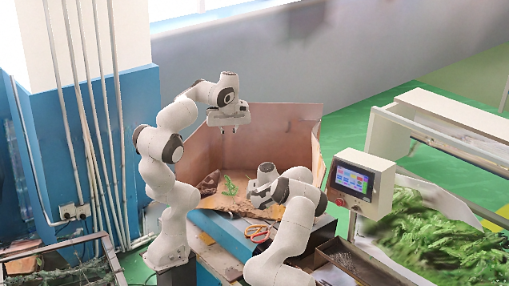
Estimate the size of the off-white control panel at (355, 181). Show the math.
True size ≈ 29.2 cm
Endpoints: (329, 173), (392, 194)
Apparent size = sqrt((392 - 329)^2 + (194 - 173)^2) = 66 px
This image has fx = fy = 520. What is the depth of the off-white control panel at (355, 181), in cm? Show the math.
Depth = focal length * true size / apparent size = 520 * 29.2 / 66 = 230.1 cm
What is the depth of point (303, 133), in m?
2.771
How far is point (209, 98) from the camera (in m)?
2.222
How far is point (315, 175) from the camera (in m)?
2.517
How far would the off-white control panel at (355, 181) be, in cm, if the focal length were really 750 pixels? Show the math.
Depth = focal length * true size / apparent size = 750 * 29.2 / 66 = 331.8 cm
